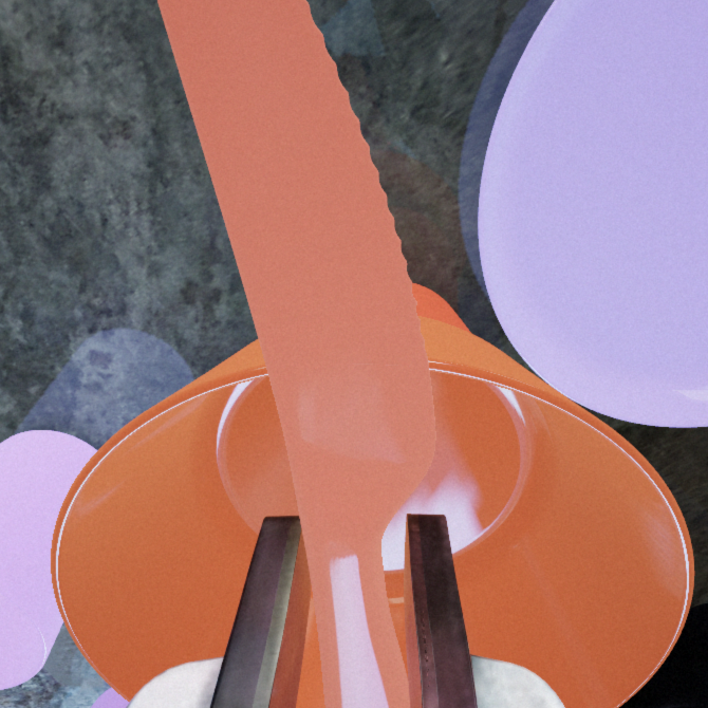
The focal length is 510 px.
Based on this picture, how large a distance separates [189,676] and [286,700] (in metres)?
0.016

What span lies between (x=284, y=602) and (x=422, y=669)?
22 mm

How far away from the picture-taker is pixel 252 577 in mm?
78

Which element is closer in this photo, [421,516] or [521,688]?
[521,688]

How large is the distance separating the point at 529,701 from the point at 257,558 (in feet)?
0.144

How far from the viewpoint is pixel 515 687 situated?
64 millimetres

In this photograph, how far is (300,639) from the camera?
0.085 metres

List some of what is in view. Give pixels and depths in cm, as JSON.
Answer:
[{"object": "red-orange utensil", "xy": [260, 129], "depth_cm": 5.6}]

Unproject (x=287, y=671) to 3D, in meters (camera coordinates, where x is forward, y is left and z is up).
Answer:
(0.074, 0.010, -0.049)

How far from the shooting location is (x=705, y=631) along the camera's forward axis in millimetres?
277

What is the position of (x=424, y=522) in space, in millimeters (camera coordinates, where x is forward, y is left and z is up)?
(86, -12, -31)

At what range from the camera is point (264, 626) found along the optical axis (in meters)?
0.071

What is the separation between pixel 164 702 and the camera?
0.211 feet

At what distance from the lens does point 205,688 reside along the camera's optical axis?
0.066 meters

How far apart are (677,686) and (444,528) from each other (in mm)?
334

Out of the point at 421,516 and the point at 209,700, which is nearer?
the point at 209,700

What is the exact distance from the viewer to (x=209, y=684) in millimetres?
66
